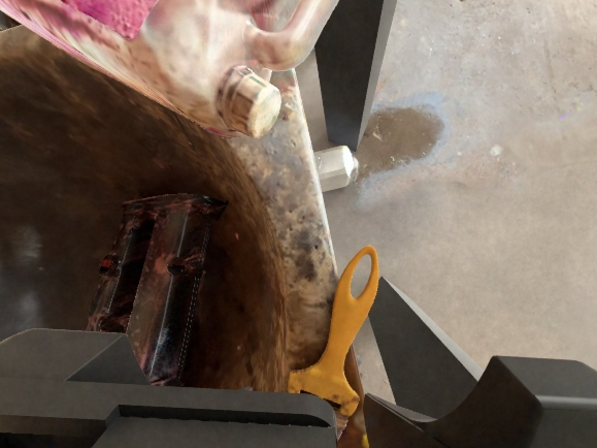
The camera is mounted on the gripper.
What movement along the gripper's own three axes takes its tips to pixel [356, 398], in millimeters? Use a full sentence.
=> The move is 41 mm right, 105 mm down and 86 mm forward.
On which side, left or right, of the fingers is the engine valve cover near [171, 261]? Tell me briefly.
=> It's left for the engine valve cover near [171, 261].
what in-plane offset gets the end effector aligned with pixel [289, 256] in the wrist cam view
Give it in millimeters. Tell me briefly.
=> 29 mm left and 29 mm up in the tool frame.
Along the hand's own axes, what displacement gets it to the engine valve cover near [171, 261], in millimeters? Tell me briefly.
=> You'd move 234 mm left, 25 mm down and 254 mm forward.
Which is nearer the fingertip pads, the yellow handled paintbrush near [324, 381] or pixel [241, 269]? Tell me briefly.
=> The yellow handled paintbrush near [324, 381] is nearest.
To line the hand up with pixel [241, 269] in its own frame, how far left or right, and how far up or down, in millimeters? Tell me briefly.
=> It's 167 mm left and 94 mm down.
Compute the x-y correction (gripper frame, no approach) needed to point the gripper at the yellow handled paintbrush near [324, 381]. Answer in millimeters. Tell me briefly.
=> You'd move 8 mm right and 89 mm down.
